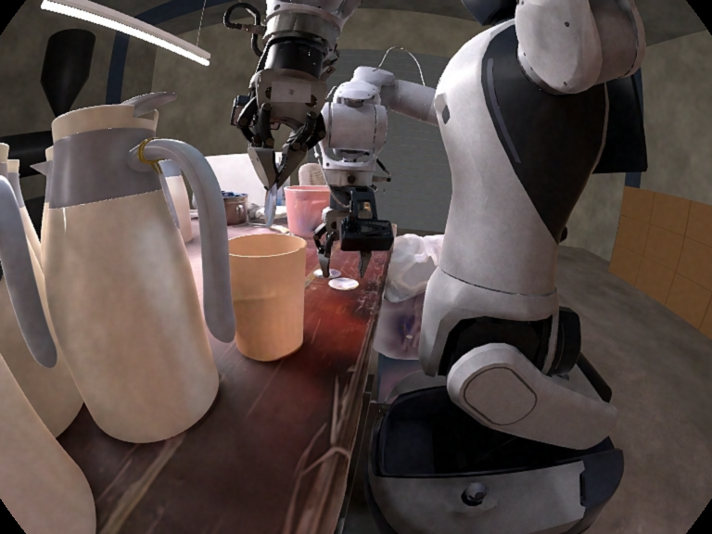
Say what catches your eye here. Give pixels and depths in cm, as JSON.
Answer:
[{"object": "cream pitcher", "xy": [121, 361], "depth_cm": 14.2}]

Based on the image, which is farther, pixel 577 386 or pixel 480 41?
pixel 577 386

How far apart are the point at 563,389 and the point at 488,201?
0.360 m

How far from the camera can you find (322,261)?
45.9 cm

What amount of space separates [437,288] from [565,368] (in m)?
0.318

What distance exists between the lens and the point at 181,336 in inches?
7.21

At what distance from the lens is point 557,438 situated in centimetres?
42.7

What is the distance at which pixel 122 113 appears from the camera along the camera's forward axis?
12.5 centimetres

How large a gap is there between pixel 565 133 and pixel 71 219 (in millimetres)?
506

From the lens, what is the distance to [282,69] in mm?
220

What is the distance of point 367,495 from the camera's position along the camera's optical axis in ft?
1.850

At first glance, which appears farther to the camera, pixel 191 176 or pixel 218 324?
pixel 218 324

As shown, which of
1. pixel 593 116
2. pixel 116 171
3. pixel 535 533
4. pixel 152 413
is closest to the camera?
pixel 116 171

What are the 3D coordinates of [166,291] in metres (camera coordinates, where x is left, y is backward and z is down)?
(0.129, -0.169, 0.017)

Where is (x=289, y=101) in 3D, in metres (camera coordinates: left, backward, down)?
(0.062, -0.238, -0.154)

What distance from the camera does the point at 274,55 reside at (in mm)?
217

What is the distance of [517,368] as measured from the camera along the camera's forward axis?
0.376 metres

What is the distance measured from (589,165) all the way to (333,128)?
1.273ft
